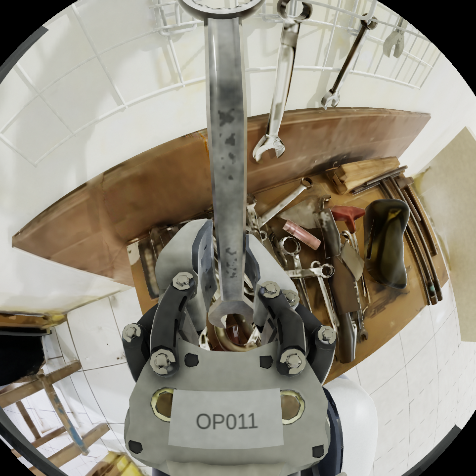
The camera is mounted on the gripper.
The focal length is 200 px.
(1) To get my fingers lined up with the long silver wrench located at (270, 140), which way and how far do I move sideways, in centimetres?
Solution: 5.0 right
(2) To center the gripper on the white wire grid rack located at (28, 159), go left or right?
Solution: left
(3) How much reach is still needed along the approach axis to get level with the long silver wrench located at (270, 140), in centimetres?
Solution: 17.4
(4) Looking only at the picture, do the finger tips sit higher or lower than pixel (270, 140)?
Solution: lower
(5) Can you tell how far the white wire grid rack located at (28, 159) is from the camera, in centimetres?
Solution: 12.1
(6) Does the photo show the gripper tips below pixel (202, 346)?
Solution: no
